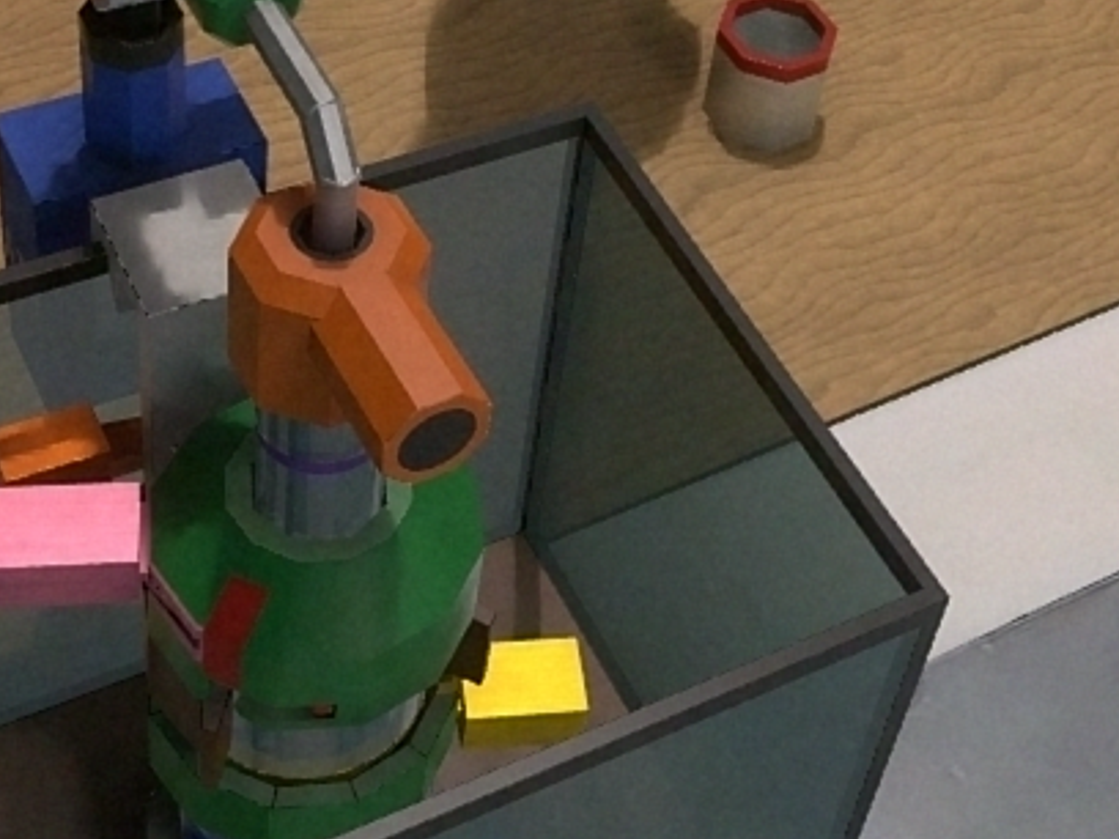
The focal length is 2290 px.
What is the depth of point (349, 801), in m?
0.448
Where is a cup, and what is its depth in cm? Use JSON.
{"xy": [780, 80], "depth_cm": 71.1}
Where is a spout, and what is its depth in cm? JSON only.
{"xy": [286, 357], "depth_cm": 37.8}
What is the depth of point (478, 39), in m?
0.751
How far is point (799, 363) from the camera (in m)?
0.670
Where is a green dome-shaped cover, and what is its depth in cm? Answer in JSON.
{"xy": [360, 596], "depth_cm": 41.3}
